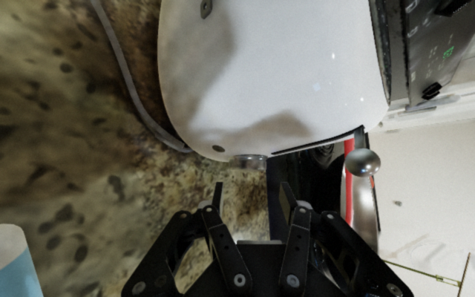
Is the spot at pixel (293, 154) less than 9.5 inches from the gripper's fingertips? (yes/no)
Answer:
yes
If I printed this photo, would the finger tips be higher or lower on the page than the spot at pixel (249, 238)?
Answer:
higher
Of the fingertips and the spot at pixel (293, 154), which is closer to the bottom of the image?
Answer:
the fingertips
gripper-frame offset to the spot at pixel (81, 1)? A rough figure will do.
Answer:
6 inches left; 7 inches up; 2 inches forward
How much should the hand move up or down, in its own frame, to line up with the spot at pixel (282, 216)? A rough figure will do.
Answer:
5 inches down
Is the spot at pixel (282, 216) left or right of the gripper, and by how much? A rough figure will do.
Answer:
3 inches right
